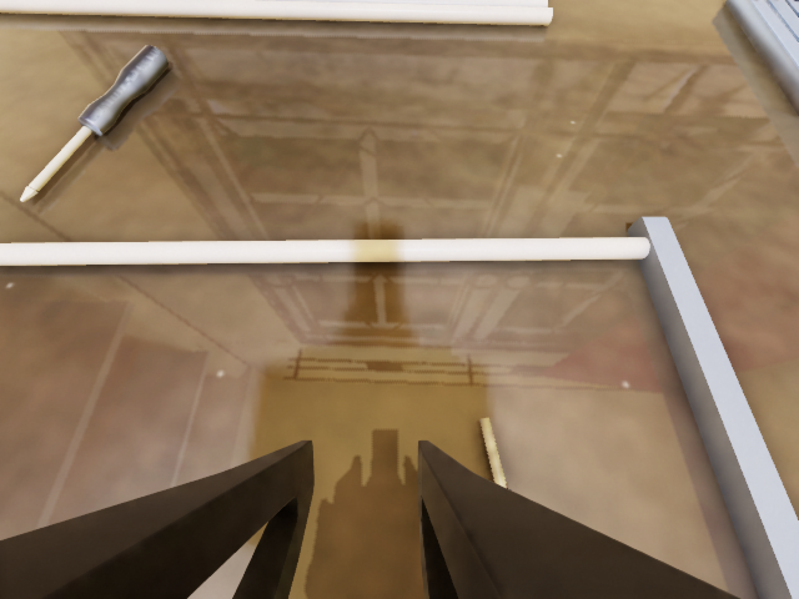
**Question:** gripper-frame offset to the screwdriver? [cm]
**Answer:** left by 19.0 cm, then up by 14.5 cm, then forward by 16.2 cm

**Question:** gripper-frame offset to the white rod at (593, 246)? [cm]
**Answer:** right by 11.4 cm, then up by 5.8 cm, then forward by 10.5 cm

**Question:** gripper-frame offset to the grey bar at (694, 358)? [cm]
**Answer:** right by 14.6 cm, then up by 0.6 cm, then forward by 7.0 cm

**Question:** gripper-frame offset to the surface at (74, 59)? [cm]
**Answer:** left by 24.9 cm, then up by 20.5 cm, then forward by 21.5 cm

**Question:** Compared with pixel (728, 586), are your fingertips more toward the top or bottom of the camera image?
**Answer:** top

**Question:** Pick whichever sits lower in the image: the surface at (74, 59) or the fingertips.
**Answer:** the fingertips

